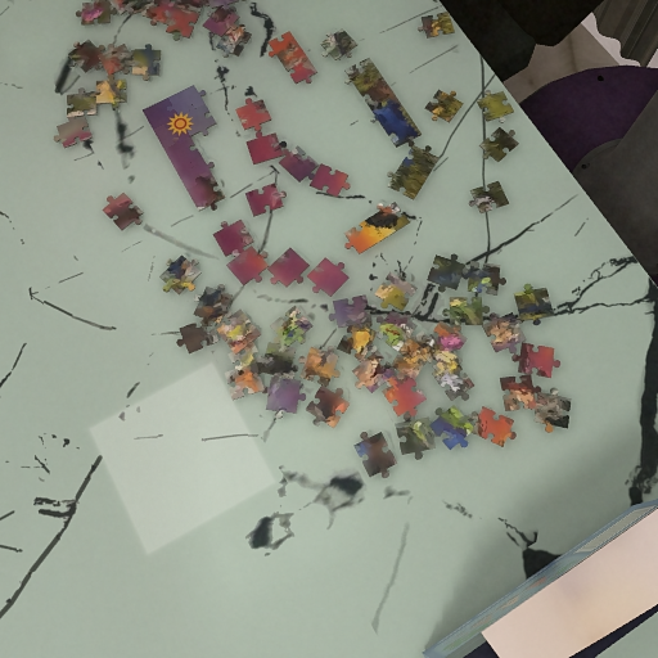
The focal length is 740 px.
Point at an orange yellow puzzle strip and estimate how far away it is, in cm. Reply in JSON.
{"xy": [390, 219], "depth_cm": 75.9}
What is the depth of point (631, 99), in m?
1.314
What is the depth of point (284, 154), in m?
0.786
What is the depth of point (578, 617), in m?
0.475
